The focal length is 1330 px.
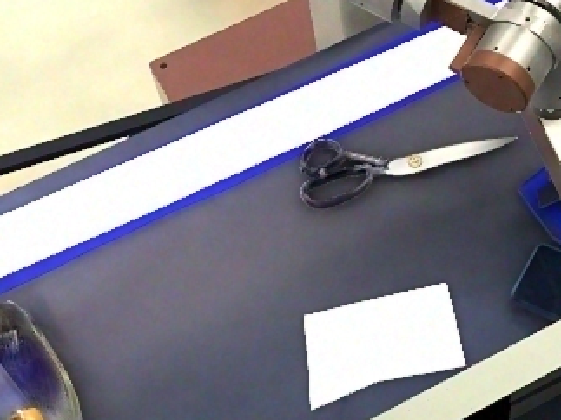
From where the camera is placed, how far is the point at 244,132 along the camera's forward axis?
154.2 centimetres

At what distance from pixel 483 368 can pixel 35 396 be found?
0.814m

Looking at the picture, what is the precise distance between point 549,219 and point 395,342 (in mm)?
219

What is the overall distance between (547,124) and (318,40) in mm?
753

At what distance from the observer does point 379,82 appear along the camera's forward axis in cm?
155.8

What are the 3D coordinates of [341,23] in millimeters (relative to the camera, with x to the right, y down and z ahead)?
(83, -257, 1816)

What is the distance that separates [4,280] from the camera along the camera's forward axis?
1477 mm

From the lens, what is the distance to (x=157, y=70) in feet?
7.253

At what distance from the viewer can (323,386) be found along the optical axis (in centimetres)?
135.6

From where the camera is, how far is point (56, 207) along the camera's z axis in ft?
4.979

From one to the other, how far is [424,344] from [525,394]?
755 mm

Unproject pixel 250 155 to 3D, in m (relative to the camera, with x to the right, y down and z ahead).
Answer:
(-0.034, -0.063, 1.526)

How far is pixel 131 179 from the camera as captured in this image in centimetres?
152.6

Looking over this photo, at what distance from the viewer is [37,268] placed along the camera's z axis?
1.480 metres

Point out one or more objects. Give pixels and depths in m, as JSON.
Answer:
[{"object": "long white strip", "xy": [184, 164], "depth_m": 1.528}, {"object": "steam iron", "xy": [0, 403], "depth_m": 1.273}, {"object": "white paper sheet", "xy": [395, 342], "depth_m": 1.373}, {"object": "black scissors", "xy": [426, 157], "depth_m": 1.484}]
